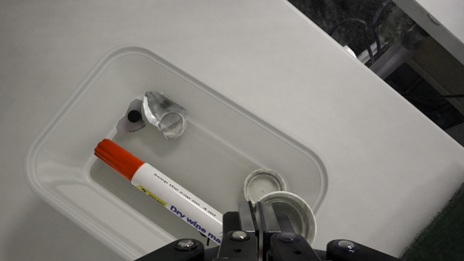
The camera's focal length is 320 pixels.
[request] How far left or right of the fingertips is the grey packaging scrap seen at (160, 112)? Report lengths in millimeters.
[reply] 64 mm to the left, roughly.
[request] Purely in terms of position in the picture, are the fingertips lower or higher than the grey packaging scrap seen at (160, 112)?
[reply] In the picture, the fingertips appear lower than the grey packaging scrap seen at (160, 112).
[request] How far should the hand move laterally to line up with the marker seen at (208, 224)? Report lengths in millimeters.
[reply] Estimate: 26 mm to the left.
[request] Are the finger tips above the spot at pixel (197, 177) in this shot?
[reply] No.
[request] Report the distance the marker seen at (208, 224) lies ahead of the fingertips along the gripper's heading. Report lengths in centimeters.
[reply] Looks like 6.3 cm.
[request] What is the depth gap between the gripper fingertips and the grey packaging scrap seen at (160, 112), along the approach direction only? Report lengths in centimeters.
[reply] The grey packaging scrap seen at (160, 112): 10.0 cm.
